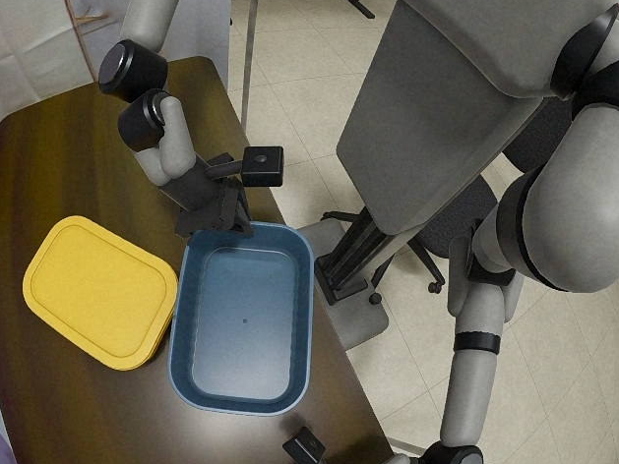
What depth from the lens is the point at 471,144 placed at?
0.870 ft

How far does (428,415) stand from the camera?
45.47 inches

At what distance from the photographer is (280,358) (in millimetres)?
412

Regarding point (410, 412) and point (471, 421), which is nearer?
point (471, 421)

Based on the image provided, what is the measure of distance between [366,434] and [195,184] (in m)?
0.441

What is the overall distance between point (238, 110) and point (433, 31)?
5.067ft

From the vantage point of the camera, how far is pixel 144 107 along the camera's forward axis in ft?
0.881

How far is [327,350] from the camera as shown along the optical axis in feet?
1.601

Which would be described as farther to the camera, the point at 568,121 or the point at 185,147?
the point at 568,121

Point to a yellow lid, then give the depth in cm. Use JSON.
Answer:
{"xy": [77, 262], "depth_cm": 39.5}

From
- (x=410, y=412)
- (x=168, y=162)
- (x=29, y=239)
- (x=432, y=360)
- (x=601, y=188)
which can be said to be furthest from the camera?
(x=432, y=360)

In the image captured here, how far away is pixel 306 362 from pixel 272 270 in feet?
0.503

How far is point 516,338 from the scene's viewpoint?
4.545 feet

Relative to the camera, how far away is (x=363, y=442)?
43.2 centimetres

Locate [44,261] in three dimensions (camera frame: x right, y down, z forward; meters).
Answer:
(-0.405, 0.050, 0.380)

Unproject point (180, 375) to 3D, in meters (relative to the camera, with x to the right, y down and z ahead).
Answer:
(-0.157, 0.178, 0.353)

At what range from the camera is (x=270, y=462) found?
395mm

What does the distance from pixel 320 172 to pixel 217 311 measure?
120.8 centimetres
